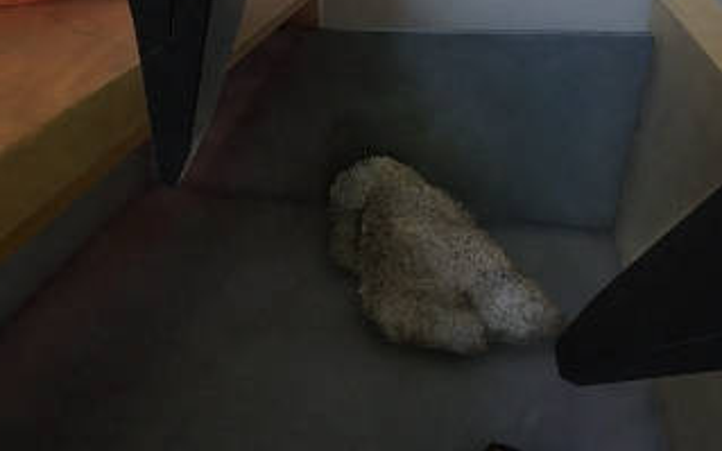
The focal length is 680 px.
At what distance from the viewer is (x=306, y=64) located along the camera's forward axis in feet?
1.845

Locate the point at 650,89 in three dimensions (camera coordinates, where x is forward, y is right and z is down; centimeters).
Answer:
(52.2, 18.7, -9.6)

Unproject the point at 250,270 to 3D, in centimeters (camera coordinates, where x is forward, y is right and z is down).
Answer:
(52.3, -9.1, 3.4)

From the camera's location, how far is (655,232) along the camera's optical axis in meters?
0.471

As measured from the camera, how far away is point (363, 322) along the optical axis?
1.563 ft

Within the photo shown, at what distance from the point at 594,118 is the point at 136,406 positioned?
386 millimetres

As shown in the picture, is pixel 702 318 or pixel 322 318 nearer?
pixel 702 318

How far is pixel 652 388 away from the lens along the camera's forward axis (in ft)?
1.447

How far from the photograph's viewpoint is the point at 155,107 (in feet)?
0.369

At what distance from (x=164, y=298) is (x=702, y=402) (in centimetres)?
32.1

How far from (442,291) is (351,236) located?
10.5 cm

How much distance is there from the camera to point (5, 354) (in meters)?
0.419

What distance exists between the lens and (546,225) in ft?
1.969

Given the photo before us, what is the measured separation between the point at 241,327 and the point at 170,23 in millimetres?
385

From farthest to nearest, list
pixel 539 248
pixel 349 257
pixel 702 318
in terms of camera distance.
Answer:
1. pixel 539 248
2. pixel 349 257
3. pixel 702 318

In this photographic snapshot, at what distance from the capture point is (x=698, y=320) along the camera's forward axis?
0.130m

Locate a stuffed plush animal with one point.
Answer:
(401,288)

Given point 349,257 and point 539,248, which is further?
point 539,248
